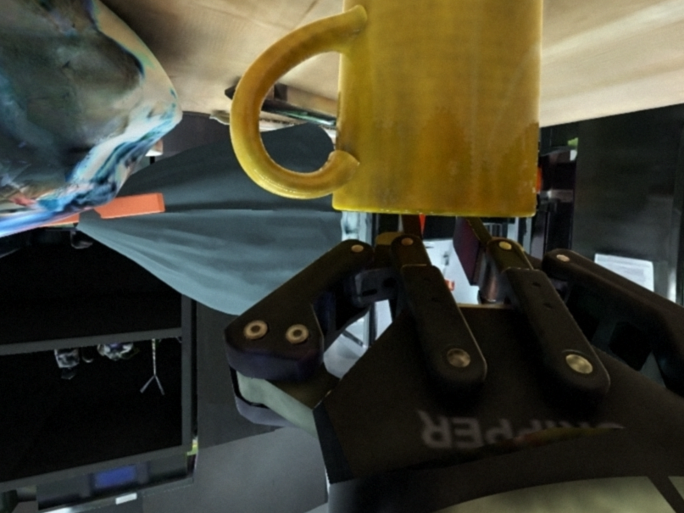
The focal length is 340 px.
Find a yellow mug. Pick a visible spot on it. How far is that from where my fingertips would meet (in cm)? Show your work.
Where the fingertips would meet: at (434, 222), depth ≈ 17.0 cm
Yellow mug: at (418, 132), depth ≈ 11.0 cm
Forward = object depth − fingertip depth = 11.0 − 17.0 = -6.0 cm
Right of the fingertips ≈ -1.6 cm
Down from the fingertips ≈ -3.0 cm
Distance = √(forward² + right² + down²) = √((-6.0)² + (-1.6)² + (-3.0)²) = 6.9 cm
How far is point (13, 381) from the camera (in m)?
1.19
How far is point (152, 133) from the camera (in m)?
0.19
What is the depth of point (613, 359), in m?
0.08
